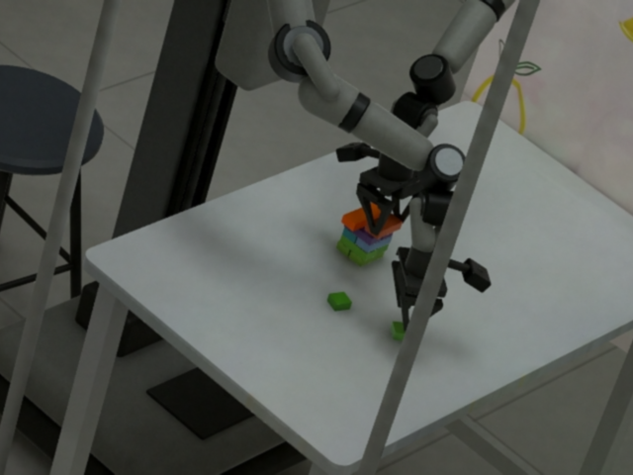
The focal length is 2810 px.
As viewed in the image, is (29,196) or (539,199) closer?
(539,199)

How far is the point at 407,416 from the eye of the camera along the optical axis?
14.003ft

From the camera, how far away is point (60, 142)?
5.116 metres

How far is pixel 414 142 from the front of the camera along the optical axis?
4.287m

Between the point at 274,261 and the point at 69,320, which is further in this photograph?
the point at 69,320

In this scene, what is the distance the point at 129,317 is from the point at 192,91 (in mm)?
487

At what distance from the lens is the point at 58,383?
4999 mm

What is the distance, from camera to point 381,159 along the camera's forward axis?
4.424 m

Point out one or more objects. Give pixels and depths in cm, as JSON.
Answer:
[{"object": "stool", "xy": [17, 122], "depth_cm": 513.3}]

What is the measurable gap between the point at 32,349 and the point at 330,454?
58.5 centimetres

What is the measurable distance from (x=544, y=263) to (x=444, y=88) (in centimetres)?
44.1

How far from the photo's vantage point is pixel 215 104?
483.2 cm

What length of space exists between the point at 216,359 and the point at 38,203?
1562 millimetres

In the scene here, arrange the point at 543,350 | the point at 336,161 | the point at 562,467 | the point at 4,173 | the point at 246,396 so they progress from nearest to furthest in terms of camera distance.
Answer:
1. the point at 246,396
2. the point at 543,350
3. the point at 336,161
4. the point at 4,173
5. the point at 562,467

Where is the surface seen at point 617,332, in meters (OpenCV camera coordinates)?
(0.494, 0.155, 4.604)

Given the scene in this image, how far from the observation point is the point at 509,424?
5549 millimetres

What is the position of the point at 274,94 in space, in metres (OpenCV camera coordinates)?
(-0.094, -0.321, 6.301)

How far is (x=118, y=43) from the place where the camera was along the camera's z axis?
248.41 inches
